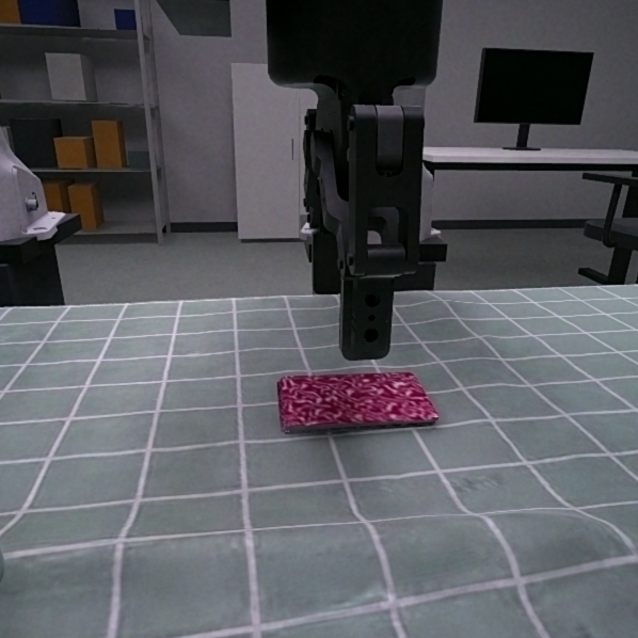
Point (355, 474) appears at a camera distance of 25 centimeters.
In camera coordinates, point (52, 567) has a depth of 19 centimeters.
Measured from the camera, point (197, 513) is 22 centimeters away.
The distance from the camera to point (14, 301) is 61 centimeters.
The distance separating point (355, 474) and point (168, 463) is roughly 9 centimeters.
The camera depth at point (14, 387) is 33 centimeters.
Ranking point (168, 463) and point (376, 635) by depth, the farther comes out as point (168, 463).
